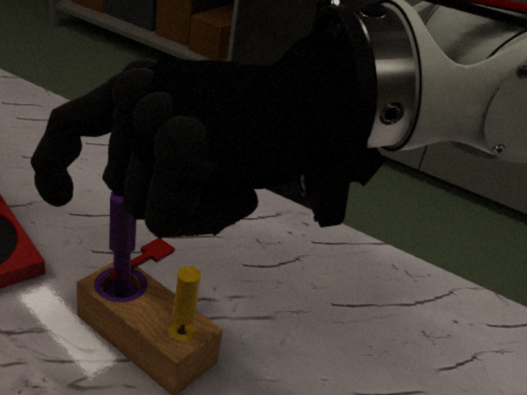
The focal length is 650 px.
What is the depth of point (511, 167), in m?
2.118
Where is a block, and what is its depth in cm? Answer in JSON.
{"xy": [151, 318], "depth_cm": 56.0}
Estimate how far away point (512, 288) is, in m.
1.896
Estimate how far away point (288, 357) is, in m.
0.603
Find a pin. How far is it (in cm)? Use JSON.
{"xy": [190, 292], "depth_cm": 51.1}
